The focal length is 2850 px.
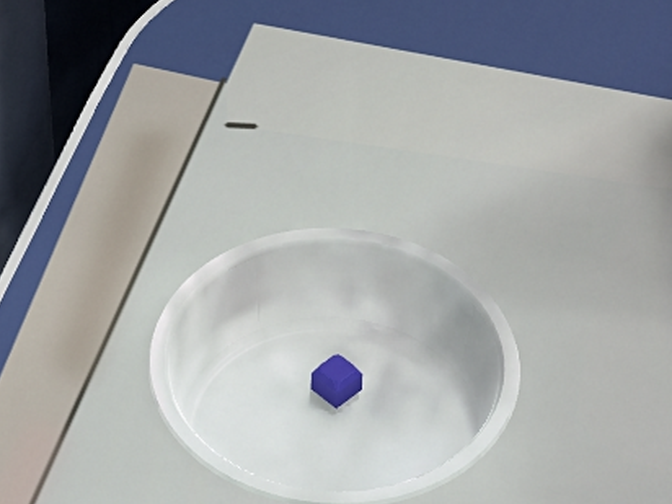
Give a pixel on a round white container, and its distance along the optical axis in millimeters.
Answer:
[398,429], 632 millimeters

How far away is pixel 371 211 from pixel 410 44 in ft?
0.19

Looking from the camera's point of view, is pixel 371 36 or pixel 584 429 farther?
pixel 371 36

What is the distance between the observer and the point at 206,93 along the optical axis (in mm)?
672

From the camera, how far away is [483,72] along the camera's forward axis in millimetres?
680

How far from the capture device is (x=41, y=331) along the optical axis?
61.7 cm

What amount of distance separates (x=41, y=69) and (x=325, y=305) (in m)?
0.11

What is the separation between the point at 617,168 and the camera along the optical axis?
65.9cm

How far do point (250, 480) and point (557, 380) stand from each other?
0.07 metres

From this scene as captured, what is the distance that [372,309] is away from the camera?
2.129ft

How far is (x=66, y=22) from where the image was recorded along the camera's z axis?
3.052ft

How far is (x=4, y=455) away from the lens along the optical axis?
593 millimetres

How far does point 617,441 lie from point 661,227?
0.07 metres

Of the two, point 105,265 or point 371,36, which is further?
point 371,36

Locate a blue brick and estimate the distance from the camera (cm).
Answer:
(335, 382), 63.0 cm

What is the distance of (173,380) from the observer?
24.37 inches

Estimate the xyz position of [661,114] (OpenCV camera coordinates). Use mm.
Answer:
(76, -32, 672)

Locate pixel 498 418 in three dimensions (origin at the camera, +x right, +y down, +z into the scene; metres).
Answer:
(0.034, 0.035, 0.603)

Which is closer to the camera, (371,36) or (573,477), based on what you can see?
(573,477)
